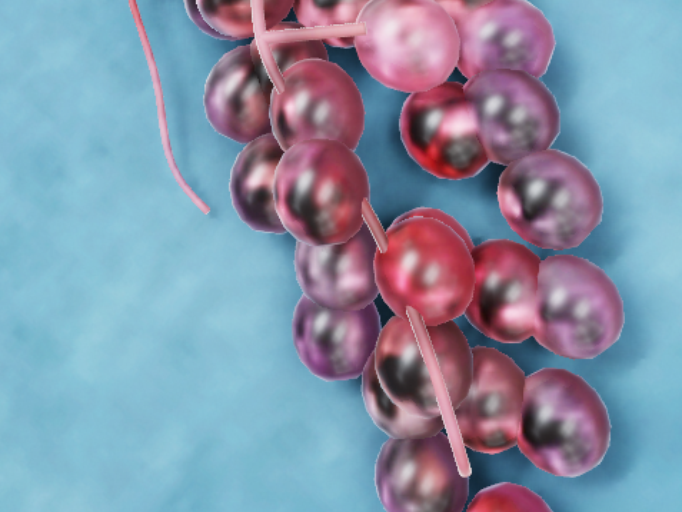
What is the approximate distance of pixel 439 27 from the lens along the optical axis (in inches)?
6.44

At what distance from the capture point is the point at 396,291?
0.159 m

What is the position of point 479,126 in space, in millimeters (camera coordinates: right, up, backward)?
(27, 25, -169)

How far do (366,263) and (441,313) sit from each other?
1.9cm

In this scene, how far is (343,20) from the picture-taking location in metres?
0.178

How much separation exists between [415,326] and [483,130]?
0.041 meters

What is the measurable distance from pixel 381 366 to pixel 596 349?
0.135 feet

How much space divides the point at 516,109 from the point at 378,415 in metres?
0.065

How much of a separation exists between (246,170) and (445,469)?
71 millimetres

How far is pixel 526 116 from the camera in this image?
0.166 meters

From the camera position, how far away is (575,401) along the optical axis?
0.164 meters

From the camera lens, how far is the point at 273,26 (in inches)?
7.19

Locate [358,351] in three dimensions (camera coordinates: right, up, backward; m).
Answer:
(0.003, -0.019, -0.174)

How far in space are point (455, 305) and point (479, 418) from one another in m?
0.023

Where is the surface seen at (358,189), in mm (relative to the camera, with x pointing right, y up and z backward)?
(3, 12, -162)

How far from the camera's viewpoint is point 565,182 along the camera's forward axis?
165 millimetres

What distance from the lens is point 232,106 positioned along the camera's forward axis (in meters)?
0.181

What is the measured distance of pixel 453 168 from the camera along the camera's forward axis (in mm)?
174
